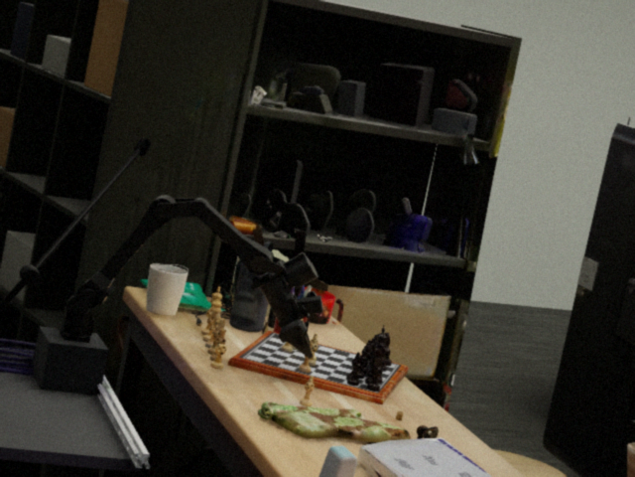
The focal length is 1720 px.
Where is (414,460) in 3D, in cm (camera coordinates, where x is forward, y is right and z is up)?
(339.3, 19.1, -43.8)

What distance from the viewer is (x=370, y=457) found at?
342.8 centimetres

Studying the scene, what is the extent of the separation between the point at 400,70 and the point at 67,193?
108.1cm

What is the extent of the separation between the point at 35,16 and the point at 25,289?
85.7 centimetres

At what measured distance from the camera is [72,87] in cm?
503.4

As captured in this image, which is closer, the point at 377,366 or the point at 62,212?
the point at 377,366

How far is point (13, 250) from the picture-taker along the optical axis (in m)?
5.366

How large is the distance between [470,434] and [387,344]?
0.421 meters

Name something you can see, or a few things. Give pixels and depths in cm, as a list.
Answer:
- white cup (167, 303): 439.5 cm

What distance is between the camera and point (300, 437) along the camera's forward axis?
3.578 metres

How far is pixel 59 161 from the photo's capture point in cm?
513.9

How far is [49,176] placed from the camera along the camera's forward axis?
202.17 inches

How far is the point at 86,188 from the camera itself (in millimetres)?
5204

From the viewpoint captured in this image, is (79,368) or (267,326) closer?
(79,368)

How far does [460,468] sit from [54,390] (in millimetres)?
1061

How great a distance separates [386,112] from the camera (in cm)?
530.7

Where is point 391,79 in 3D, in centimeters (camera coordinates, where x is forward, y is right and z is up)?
(529.4, 22.8, 48.8)

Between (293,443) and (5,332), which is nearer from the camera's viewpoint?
(293,443)
